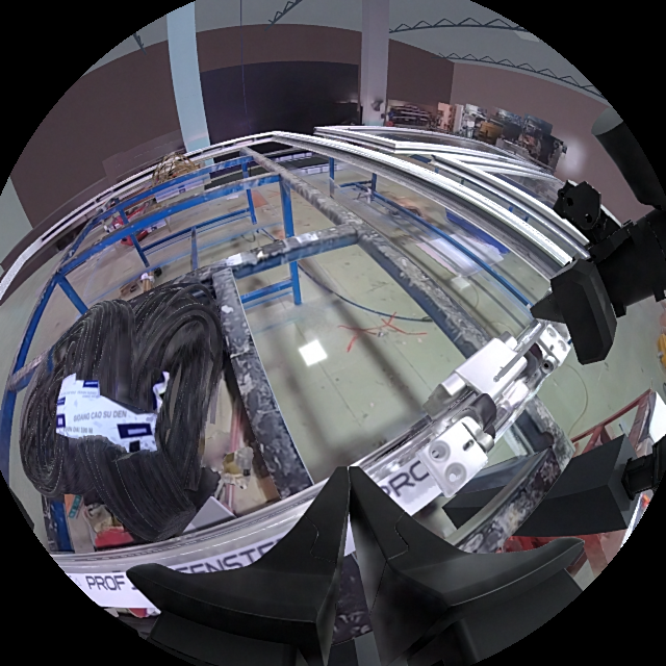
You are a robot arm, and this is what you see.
How far away from the fingertips is the point at (187, 462)? Use cm.
about 29.7 cm

Report the horizontal and vertical correction that brings the gripper in line with the point at (114, 492). Use cm.
left by 21.6 cm, then down by 10.3 cm

quick check: the point at (111, 343) left or right of the tool tip
left

What advance is still needed to bring the fingertips level with the point at (111, 343)? Use cm.
about 12.6 cm

